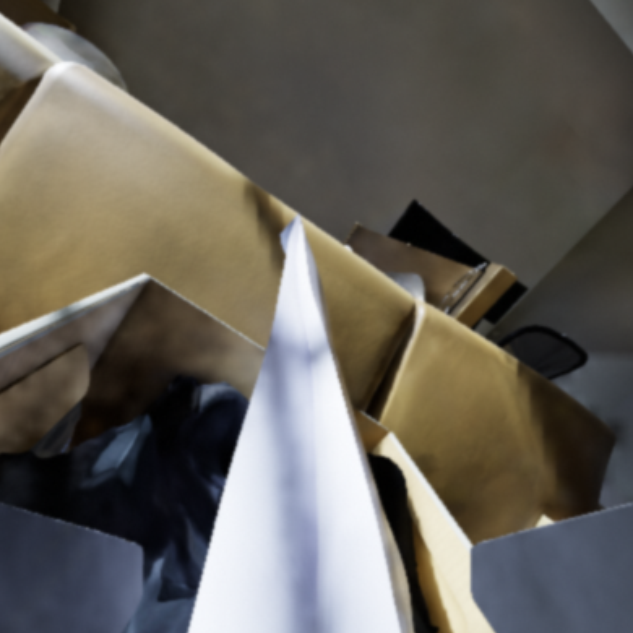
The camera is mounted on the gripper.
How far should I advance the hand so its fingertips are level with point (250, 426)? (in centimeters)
Around 4.8 cm to go.

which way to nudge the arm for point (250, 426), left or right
Left, that's it.

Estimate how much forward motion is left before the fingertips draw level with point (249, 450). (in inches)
1.7 in ahead.

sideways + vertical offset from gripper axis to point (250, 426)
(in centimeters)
Shift 2.0 cm left and 1.6 cm up.

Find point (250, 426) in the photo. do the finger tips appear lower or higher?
In the photo, the finger tips appear lower than point (250, 426).

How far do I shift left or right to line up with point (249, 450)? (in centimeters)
It comes to 2.0 cm left.

